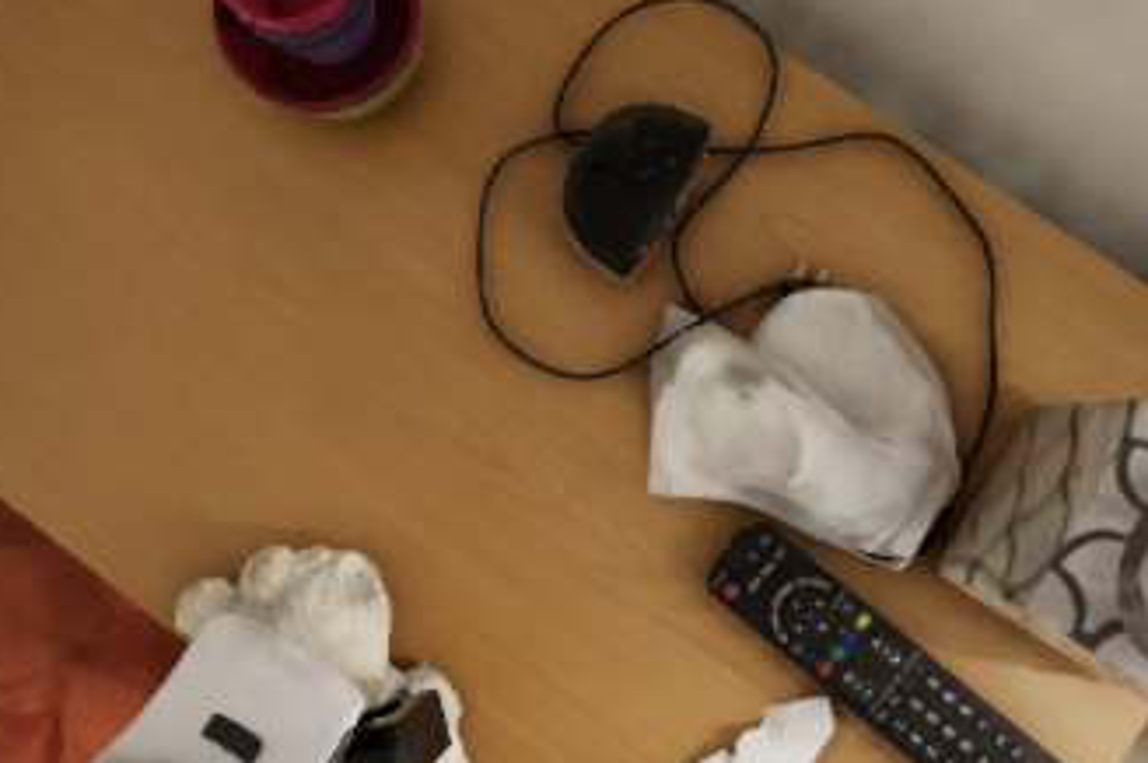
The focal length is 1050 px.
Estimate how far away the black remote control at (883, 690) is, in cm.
54.2
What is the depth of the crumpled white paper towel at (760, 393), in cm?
56.6
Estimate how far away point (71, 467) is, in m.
0.626
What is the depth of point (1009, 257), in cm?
59.5
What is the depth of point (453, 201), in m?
0.623
